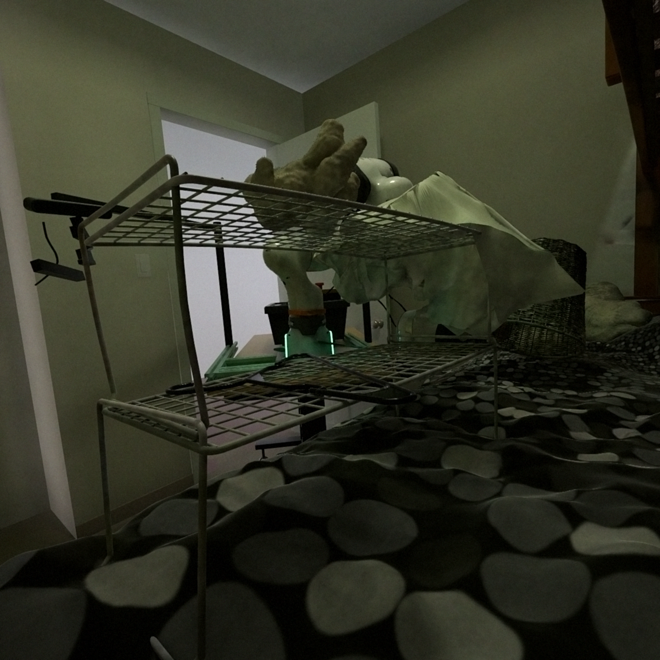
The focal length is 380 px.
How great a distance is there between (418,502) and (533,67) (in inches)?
84.71

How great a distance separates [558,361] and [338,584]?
1.018 metres

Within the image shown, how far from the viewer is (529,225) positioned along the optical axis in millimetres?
1907

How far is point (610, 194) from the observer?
5.517ft

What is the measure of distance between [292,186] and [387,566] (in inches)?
16.51

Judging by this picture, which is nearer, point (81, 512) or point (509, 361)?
point (509, 361)

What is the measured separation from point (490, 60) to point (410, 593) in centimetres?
237.3

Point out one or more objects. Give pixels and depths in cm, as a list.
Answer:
- wicker basket [556, 310]: 92.1 cm
- white wire shelf rack [201, 638]: 26.6 cm
- black hanger [385, 398]: 31.8 cm

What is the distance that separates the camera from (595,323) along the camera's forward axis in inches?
53.56

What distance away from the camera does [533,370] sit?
1.067m

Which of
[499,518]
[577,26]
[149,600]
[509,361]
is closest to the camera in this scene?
[149,600]

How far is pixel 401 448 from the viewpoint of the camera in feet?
2.114

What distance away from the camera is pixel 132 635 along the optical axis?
307 millimetres

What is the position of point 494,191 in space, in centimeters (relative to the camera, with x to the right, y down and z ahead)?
(86.5, -72.7, 199.1)

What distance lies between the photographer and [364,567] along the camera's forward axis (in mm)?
358

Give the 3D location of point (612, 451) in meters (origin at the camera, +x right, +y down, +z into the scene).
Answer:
(0.450, 0.193, 0.604)

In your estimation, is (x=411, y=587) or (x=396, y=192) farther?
(x=396, y=192)

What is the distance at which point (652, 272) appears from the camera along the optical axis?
1.514 meters
